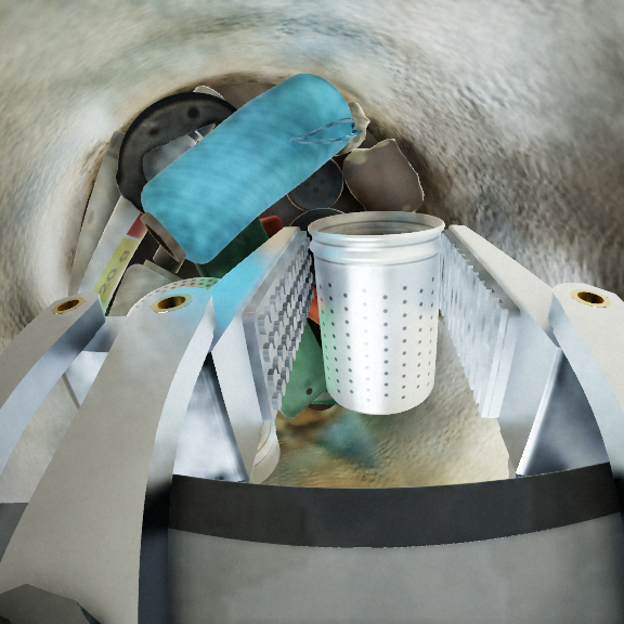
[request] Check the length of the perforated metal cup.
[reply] roughly 0.064 metres
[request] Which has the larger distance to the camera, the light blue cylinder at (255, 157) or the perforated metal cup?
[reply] the perforated metal cup
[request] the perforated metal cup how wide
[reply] roughly 0.034 metres
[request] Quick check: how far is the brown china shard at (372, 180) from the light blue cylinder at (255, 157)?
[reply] roughly 0.049 metres
